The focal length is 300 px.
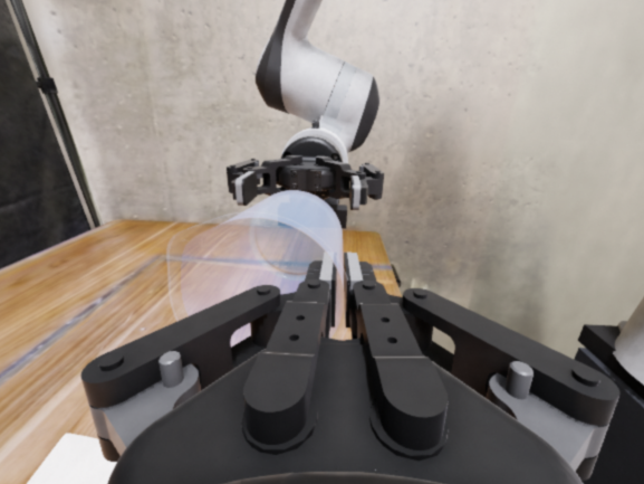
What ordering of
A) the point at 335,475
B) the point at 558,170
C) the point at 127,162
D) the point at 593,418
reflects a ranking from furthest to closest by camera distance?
the point at 127,162 → the point at 558,170 → the point at 593,418 → the point at 335,475

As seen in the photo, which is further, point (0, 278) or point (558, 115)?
point (558, 115)

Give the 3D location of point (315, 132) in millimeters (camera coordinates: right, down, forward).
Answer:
(-8, -138, 366)

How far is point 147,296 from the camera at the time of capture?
48.8cm

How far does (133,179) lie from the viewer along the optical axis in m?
0.797

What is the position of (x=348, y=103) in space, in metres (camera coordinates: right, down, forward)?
(0.037, -0.189, 0.395)

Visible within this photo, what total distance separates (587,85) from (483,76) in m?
0.234

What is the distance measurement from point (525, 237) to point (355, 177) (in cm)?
73.9

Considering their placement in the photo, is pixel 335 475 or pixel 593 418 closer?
pixel 335 475

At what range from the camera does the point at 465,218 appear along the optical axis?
77.3 cm

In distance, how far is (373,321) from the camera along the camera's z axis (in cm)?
8.2

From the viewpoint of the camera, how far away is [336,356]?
7.8 centimetres

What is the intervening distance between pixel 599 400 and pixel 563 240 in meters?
0.924

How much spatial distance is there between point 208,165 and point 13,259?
1.426ft

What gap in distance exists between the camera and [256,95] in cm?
70.1

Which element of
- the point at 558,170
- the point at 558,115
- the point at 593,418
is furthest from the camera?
the point at 558,170

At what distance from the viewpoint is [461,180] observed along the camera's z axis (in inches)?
29.08

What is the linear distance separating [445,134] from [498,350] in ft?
2.407

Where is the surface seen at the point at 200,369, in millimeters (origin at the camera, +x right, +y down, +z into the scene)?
(-35, 37, 87)

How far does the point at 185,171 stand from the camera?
0.779 m

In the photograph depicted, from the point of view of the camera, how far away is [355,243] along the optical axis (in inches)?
28.48

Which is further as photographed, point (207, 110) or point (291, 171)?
point (207, 110)

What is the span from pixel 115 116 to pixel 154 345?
88.1cm
